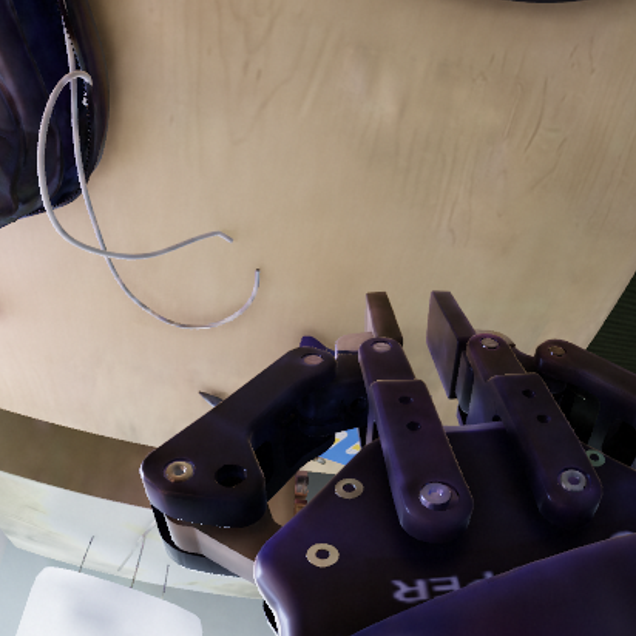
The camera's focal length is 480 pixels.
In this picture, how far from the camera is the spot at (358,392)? about 0.124 metres
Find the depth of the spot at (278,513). about 0.656 metres
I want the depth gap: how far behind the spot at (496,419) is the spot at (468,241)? about 0.182 metres
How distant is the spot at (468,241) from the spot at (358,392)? about 0.196 metres
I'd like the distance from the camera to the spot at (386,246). about 0.291 metres
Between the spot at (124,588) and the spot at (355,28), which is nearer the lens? the spot at (355,28)
